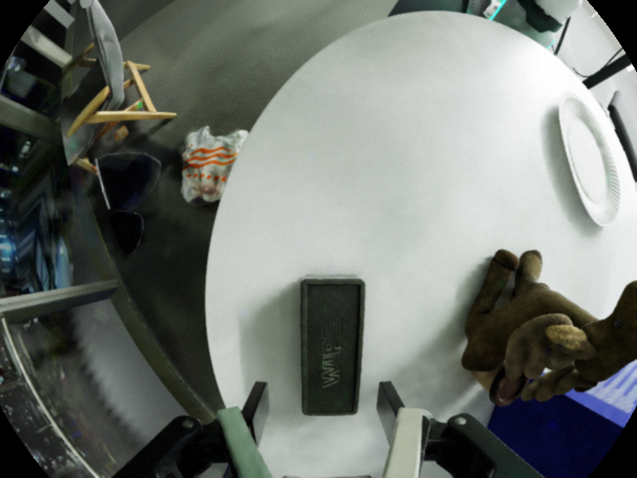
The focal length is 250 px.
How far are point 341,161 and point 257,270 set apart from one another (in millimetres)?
122

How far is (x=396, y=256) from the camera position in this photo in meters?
0.212

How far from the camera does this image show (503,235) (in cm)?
21.2

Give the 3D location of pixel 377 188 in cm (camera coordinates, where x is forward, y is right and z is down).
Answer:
(21.4, 5.3, -4.5)

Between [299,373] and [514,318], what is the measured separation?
0.194 meters

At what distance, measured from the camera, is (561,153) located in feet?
0.703

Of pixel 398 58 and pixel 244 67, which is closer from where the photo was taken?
pixel 398 58

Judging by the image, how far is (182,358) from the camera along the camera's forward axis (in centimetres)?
127.1

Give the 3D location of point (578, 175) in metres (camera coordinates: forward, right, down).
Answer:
(0.210, 0.383, -0.093)

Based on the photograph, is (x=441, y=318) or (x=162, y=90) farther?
(x=162, y=90)

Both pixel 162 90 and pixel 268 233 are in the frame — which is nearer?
pixel 268 233

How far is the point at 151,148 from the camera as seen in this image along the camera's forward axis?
4.234 ft

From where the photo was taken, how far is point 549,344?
0.294ft

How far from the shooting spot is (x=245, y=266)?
0.212 m

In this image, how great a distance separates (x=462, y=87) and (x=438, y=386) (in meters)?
0.334

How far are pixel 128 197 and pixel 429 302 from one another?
151.4cm

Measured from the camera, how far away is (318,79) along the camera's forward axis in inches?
8.51
